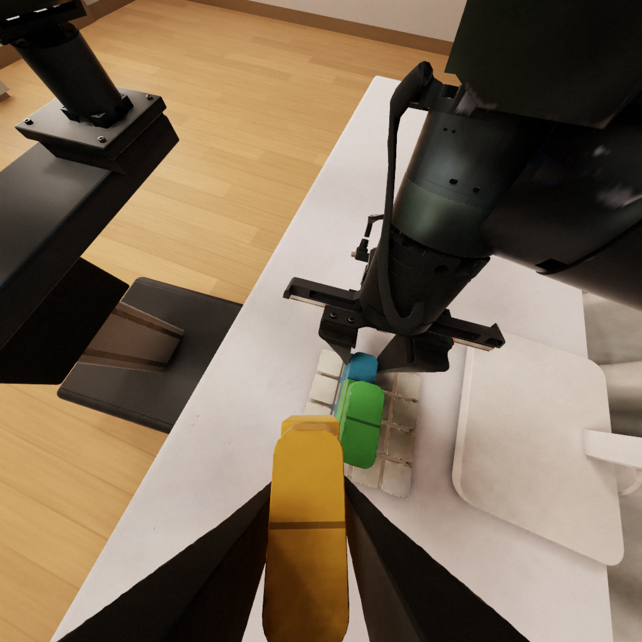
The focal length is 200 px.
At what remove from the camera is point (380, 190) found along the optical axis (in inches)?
14.86

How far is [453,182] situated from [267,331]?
248mm

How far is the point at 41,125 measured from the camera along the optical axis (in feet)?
0.77

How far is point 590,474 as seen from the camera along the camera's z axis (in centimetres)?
21.2

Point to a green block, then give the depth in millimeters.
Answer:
(353,409), 154 millimeters

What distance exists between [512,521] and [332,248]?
0.39 m

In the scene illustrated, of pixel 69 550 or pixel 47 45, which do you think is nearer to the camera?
pixel 47 45

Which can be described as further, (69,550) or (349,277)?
(69,550)

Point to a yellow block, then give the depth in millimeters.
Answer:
(311, 550), 67 millimeters

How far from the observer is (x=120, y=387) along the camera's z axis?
69.7 centimetres

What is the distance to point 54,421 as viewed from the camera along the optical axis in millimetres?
885

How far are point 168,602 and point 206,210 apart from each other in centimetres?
169.8

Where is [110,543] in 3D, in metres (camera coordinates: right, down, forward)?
(-0.213, 0.225, 0.198)

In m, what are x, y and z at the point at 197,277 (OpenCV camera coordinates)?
(-0.727, -0.257, 1.154)

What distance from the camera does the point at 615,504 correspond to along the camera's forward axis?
0.20 meters

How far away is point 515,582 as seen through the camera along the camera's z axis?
195 mm

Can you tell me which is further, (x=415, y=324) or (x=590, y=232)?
(x=415, y=324)

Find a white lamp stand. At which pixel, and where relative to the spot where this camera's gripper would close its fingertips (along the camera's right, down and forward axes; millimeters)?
[545, 432], offset (263, 47, 124)

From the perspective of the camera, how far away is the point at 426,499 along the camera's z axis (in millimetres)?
216

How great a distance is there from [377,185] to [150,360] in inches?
32.52
